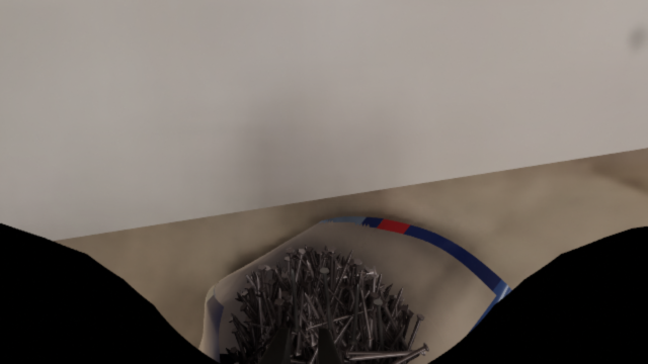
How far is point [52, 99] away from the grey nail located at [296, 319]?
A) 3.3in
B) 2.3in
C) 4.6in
C)
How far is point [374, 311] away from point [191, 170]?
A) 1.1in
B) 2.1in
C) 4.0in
C)
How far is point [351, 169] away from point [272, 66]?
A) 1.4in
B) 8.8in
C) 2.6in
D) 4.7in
A)
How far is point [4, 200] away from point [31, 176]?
0.4in.
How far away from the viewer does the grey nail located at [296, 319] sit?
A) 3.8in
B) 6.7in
B)
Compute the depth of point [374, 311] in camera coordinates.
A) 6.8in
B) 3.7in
A)
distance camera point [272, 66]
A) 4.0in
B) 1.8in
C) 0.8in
A)
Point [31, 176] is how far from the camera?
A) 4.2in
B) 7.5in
A)
